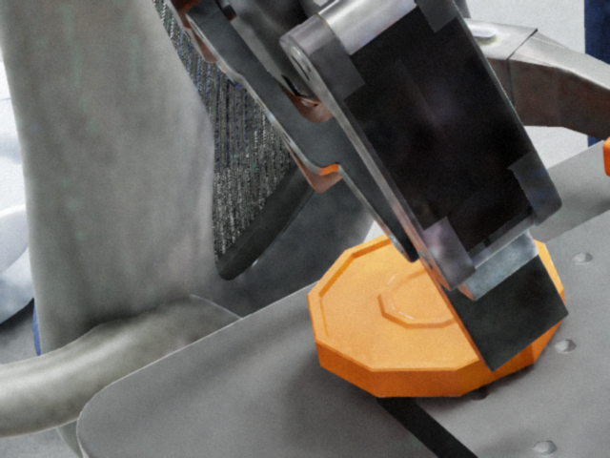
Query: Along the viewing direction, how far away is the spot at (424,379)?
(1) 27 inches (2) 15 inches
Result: 2
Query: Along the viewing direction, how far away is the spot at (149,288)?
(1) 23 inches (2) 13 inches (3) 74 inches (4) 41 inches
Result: 1
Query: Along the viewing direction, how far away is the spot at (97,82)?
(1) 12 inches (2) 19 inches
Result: 2
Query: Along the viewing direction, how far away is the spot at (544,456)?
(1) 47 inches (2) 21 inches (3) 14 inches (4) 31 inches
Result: 3
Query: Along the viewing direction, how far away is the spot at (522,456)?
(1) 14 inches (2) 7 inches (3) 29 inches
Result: 1
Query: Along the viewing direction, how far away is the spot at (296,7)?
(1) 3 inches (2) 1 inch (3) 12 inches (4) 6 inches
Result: 3
